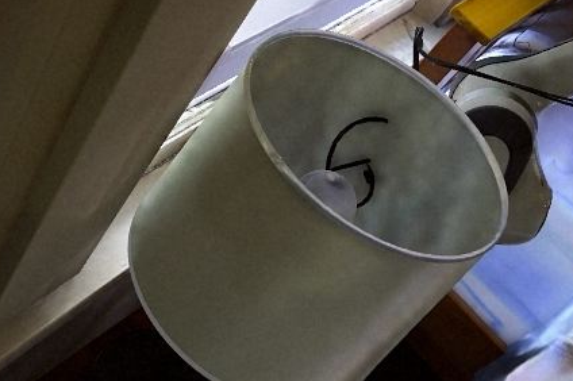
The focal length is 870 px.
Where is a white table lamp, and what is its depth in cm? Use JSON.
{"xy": [231, 206], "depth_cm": 68.7}
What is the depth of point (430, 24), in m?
1.529
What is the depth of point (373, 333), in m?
0.717
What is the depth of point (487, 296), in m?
1.353
